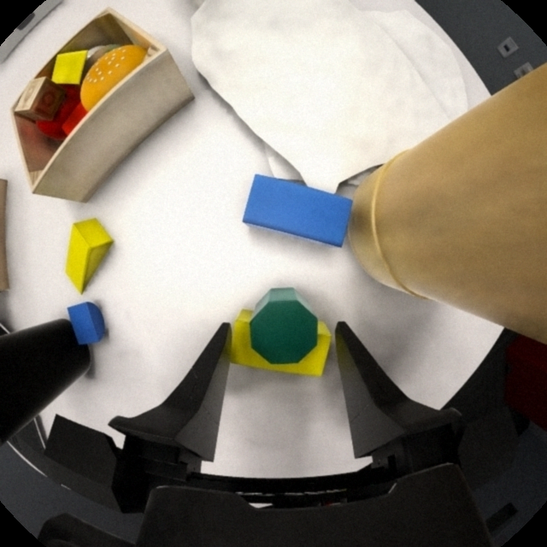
Q1. Quick one: the small blue block at (93, 330) nearer the lens than the green octagonal block at (285, 314)? Answer yes or no.
A1. no

Q2. i need the depth for the surface at (394, 154)
Use inches.
A2. about 5.7 inches

Q3. Is the yellow triangle block at (79, 266) farther from the camera than the wooden box at (67, 163), or is it the other way around?
A3. the yellow triangle block

Q4. How far off is the surface at (122, 381) from the surface at (394, 154)? Use inches.
A4. about 11.6 inches

Q5. How much distance lies between the green octagonal block at (285, 314) and the small blue block at (93, 330), point to point? Use inches.
A5. about 6.3 inches

Q6. How far does the surface at (122, 381) lie from the point of view of this shot? Use inches.
A6. about 7.2 inches

Q7. Work out whether the surface at (10, 190) or the surface at (210, 427) is the more distant one.
A7. the surface at (10, 190)

